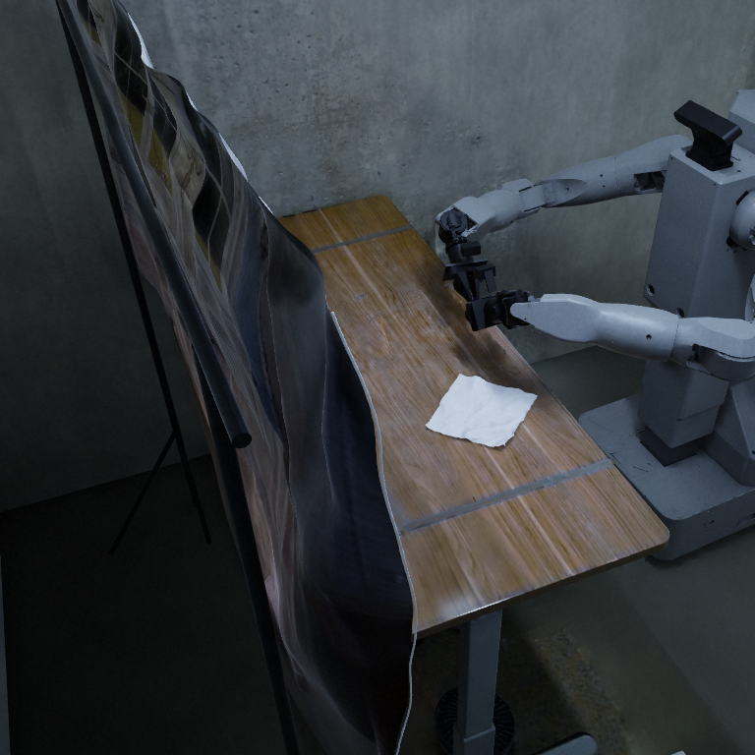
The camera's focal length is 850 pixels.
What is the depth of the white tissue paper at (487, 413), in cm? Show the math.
Real size ≈ 18.2 cm
Edge pixels: (441, 399), (519, 423)
Size in the image = √((519 - 441)² + (423 - 399)²) = 82 px
Distance = focal length · real size / size in the image = 850 · 18.2 / 82 = 188.7 cm
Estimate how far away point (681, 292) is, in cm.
215.8
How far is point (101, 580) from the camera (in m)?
2.656
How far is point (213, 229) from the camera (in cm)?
124.5
